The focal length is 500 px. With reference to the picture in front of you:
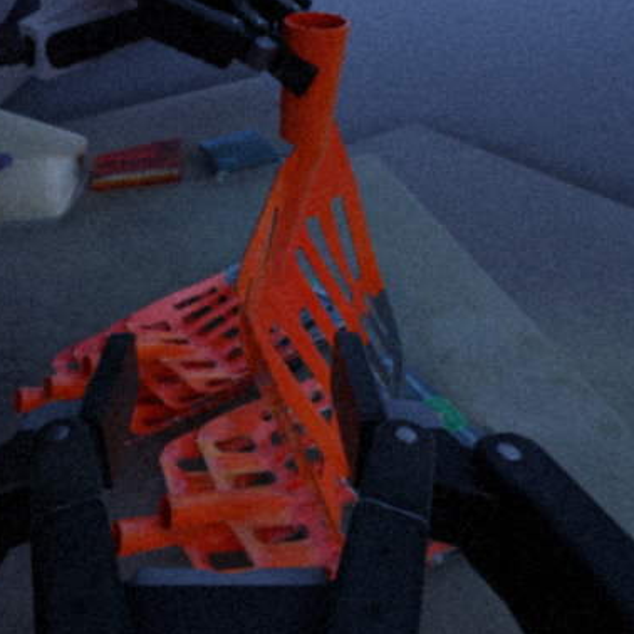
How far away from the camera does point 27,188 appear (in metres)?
1.363

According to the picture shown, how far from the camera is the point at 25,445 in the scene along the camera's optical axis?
0.332 ft

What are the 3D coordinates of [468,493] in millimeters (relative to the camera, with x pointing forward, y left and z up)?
(105, -27, -31)

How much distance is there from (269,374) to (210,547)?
0.459m

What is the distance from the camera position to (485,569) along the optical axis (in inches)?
4.39

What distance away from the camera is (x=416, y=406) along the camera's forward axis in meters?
0.124

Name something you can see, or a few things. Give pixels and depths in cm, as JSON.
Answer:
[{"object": "blue case", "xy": [233, 158], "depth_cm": 161.7}, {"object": "off-white angular container", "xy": [9, 181], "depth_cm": 137.6}]

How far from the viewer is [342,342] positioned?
0.458ft

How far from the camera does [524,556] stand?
0.378ft

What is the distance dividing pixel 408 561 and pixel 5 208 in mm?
1634

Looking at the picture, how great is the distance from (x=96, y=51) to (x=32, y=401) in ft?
1.965

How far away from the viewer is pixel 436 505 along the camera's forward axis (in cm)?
10.8

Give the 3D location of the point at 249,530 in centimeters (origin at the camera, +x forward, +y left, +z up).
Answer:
(65.4, 9.4, -25.3)

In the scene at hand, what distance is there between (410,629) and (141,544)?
0.600m

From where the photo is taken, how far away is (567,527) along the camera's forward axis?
0.306 feet
